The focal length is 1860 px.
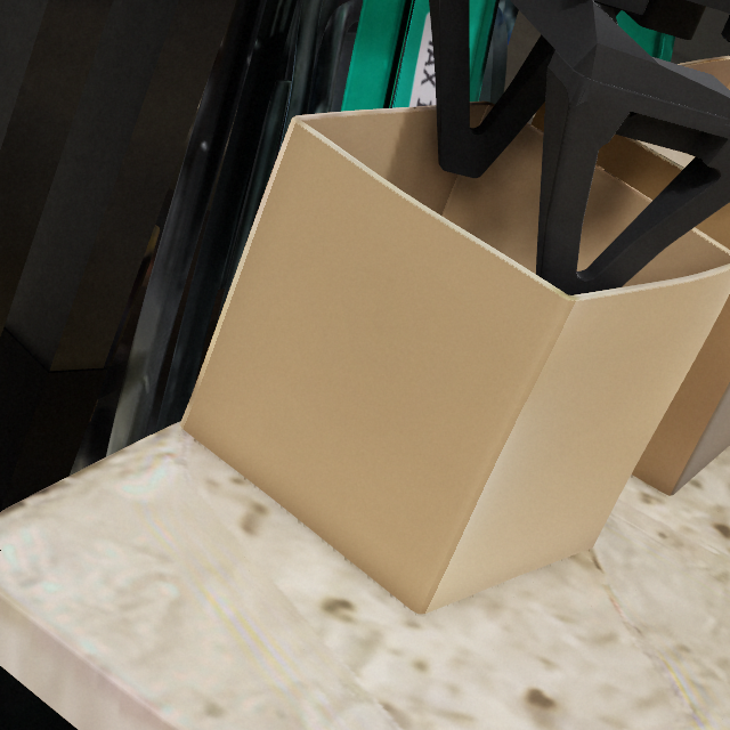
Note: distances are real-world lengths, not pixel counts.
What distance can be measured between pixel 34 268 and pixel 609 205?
2.301ft

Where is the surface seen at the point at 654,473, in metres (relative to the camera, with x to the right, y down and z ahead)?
(0.106, 0.040, 0.679)

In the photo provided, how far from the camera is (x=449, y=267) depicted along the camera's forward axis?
1.688ft

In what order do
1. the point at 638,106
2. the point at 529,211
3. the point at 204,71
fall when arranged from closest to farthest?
1. the point at 638,106
2. the point at 529,211
3. the point at 204,71

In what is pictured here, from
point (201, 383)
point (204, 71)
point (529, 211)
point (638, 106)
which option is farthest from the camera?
point (204, 71)

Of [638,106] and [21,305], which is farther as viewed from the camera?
[21,305]

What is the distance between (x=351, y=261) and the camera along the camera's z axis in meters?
0.536

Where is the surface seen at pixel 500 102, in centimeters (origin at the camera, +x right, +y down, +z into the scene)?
(4.4, -8.5, 60.3)

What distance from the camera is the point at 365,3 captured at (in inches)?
72.07

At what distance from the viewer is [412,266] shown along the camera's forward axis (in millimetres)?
523

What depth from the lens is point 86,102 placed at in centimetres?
118.9

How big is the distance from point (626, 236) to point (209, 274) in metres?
1.490

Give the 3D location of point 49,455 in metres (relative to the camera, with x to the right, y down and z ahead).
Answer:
(-0.216, 0.062, 1.272)

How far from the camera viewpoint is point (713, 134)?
1.574 feet

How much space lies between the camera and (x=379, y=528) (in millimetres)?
543

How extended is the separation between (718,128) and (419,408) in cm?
11.7

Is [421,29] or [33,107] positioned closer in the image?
[33,107]

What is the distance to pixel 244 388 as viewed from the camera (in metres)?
0.567

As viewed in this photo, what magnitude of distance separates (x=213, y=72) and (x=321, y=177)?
1415 millimetres

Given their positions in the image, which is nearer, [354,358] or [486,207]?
[354,358]

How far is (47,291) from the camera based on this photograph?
1226 mm

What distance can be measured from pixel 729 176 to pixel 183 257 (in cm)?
153.0

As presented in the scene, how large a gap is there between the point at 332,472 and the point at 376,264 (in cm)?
6.6
